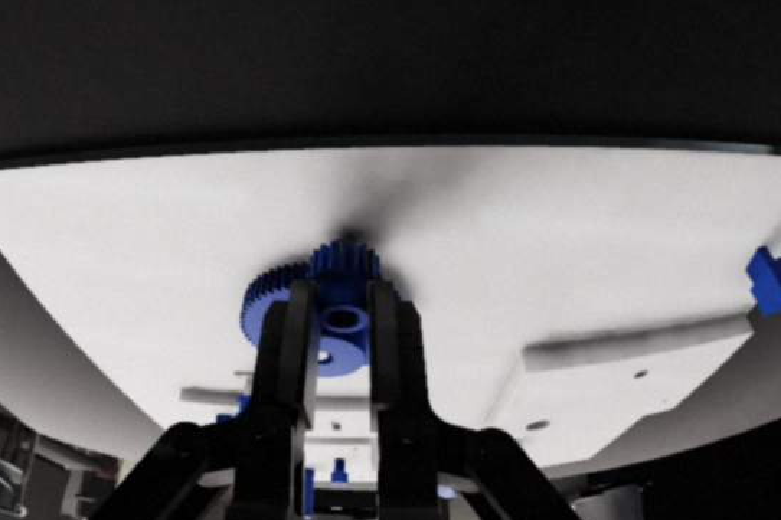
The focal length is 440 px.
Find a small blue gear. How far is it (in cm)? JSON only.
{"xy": [333, 274], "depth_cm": 12.4}
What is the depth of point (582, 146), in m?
0.116
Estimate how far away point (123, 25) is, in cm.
9.7
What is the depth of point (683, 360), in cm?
19.0
